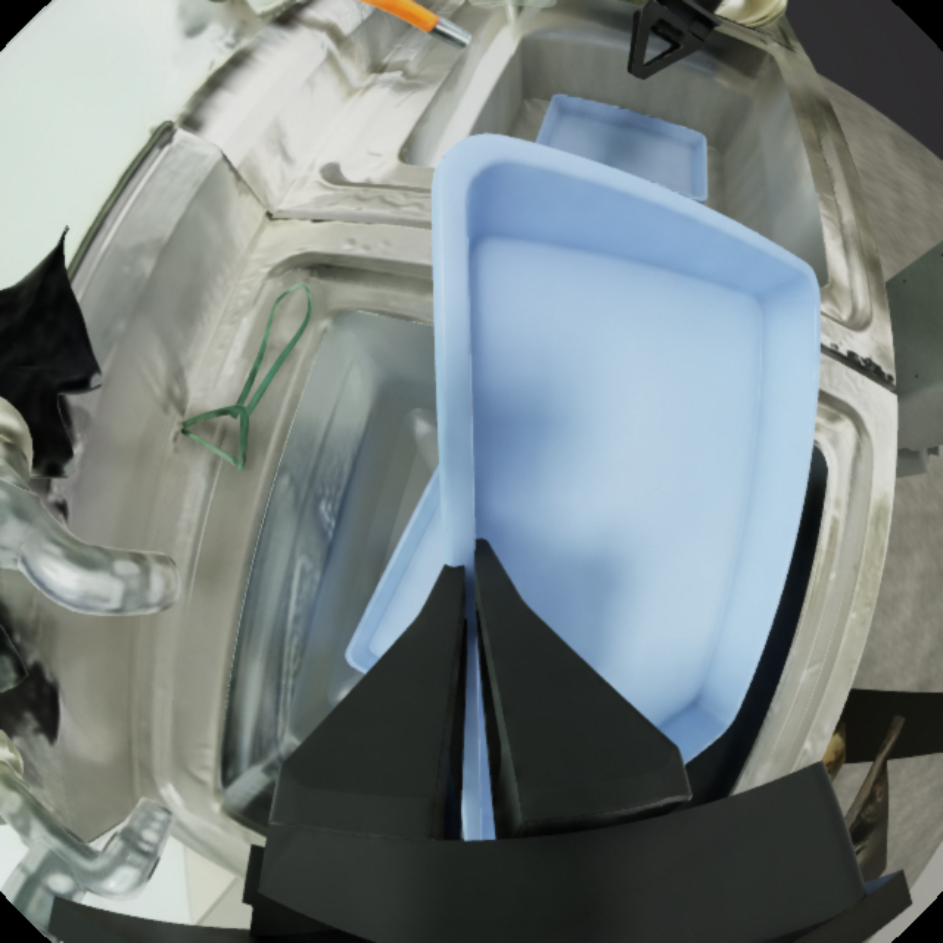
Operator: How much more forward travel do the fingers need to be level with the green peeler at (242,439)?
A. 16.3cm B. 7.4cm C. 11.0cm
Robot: A
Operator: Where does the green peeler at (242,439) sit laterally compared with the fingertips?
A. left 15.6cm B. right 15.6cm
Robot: A
